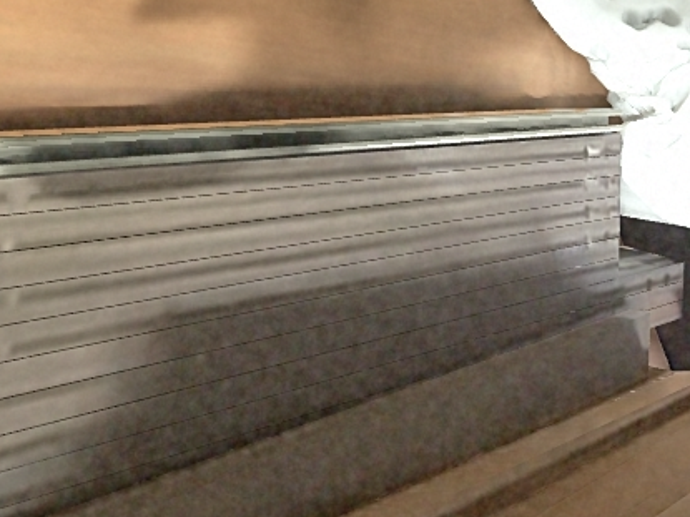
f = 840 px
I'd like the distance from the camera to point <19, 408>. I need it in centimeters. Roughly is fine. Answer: 25 cm
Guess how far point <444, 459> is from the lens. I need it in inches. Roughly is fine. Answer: 15 in
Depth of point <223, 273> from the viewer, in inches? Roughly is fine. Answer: 12 in
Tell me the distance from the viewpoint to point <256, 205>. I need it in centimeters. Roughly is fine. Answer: 30 cm
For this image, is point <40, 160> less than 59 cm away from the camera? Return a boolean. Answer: True
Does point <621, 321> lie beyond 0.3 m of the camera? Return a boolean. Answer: True
